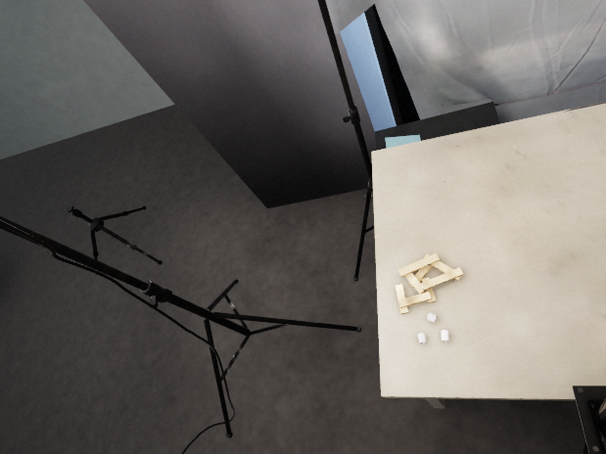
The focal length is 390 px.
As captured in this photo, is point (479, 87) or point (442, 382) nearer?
point (442, 382)

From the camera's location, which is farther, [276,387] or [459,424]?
[276,387]

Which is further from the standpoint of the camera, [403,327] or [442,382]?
[403,327]

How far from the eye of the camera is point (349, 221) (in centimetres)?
201.2

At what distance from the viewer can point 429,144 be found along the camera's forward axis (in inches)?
45.12

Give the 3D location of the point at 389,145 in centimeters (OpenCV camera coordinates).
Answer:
(27.9, -26.5, 127.6)

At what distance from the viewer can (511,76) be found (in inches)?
44.77

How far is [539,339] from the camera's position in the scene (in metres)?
0.811

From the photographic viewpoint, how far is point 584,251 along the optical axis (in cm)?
85.6

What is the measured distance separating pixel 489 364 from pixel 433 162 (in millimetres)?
549

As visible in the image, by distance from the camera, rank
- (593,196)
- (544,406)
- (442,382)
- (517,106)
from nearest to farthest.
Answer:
(442,382) < (593,196) < (517,106) < (544,406)

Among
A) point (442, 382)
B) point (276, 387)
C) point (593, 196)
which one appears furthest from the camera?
point (276, 387)

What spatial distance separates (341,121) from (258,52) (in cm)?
45.3

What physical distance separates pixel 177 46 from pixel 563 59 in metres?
1.192

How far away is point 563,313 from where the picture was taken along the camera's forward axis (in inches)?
32.15

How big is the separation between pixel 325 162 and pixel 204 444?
54.93 inches

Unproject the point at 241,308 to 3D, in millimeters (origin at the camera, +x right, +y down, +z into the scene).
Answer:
(-316, 418, 2010)

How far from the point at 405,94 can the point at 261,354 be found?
138.1cm

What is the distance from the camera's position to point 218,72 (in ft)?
4.782

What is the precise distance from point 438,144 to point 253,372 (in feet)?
4.255

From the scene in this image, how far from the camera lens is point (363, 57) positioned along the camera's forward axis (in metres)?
1.333

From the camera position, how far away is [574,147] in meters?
0.976

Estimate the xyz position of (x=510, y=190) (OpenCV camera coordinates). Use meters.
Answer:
(0.518, -0.092, 0.986)
